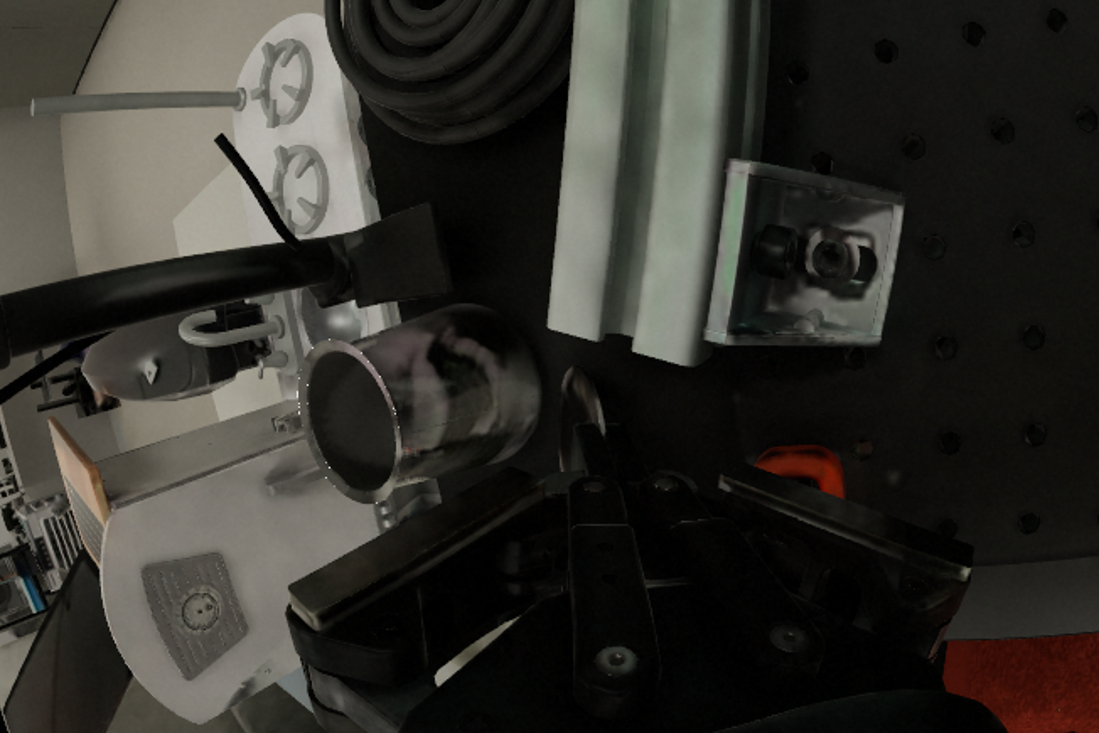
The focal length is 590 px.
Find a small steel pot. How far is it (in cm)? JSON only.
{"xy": [477, 408], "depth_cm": 18.6}
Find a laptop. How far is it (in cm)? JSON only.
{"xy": [58, 664], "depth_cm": 46.2}
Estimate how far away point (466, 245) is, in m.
0.222
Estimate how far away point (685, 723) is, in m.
0.064
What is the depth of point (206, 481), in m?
0.534
